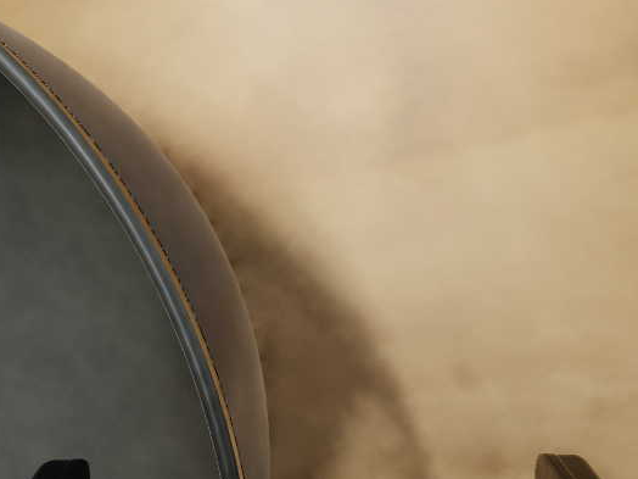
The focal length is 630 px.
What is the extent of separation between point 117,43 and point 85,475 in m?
0.090

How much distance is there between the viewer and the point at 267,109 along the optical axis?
0.437ft

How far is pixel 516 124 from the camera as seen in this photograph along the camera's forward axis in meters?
0.123

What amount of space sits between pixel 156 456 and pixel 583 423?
92 millimetres

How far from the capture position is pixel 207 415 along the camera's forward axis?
7.3cm

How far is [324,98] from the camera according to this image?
0.130m

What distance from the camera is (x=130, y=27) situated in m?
0.136

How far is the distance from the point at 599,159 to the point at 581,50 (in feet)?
0.068

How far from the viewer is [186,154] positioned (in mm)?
139

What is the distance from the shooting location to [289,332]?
0.143 meters

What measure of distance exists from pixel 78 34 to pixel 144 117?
2.5cm

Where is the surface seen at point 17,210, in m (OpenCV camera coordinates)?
(-0.071, -0.007, 0.146)

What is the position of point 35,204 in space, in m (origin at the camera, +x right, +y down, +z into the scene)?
(-0.066, -0.009, 0.144)

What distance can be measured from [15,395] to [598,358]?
134 mm

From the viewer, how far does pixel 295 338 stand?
143mm

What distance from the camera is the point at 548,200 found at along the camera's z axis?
0.125 meters

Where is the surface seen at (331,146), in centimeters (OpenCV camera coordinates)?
(0.2, -2.0, 13.2)

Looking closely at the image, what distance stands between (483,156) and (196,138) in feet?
0.202
